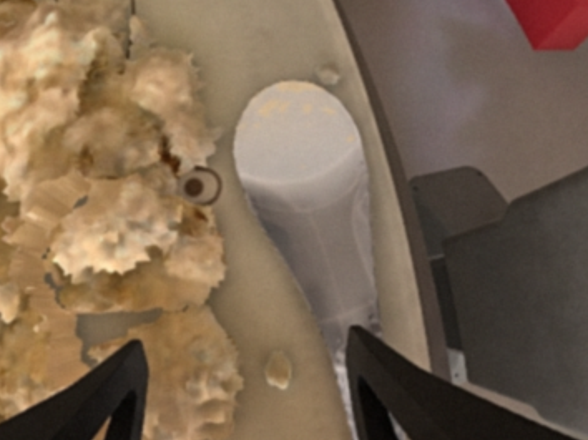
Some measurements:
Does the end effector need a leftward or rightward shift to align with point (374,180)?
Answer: right
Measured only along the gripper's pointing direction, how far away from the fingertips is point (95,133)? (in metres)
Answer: 0.098 metres
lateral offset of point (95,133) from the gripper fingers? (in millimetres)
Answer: left 75 millimetres
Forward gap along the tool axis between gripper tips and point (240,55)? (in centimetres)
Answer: 14.6 centimetres
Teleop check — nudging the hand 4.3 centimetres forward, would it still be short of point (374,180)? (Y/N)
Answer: Y
